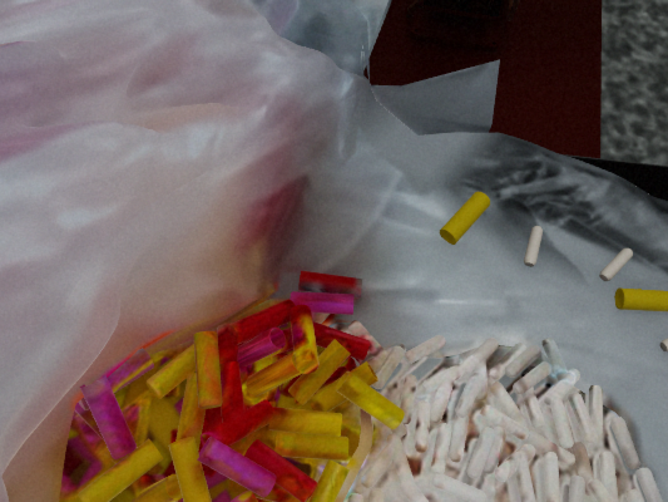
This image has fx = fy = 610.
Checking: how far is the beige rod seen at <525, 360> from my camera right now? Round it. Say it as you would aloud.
forty-one centimetres
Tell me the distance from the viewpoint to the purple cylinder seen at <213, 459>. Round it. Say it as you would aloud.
thirty-three centimetres
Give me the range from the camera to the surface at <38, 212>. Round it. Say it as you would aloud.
twenty-five centimetres
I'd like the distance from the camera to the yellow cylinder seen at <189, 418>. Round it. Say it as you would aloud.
thirty-six centimetres
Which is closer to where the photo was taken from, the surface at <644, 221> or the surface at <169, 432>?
the surface at <169, 432>
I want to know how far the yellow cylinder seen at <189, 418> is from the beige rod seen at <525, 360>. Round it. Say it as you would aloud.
twenty-two centimetres
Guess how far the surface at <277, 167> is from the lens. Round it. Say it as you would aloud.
forty-one centimetres
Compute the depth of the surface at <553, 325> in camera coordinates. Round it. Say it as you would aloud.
forty-three centimetres
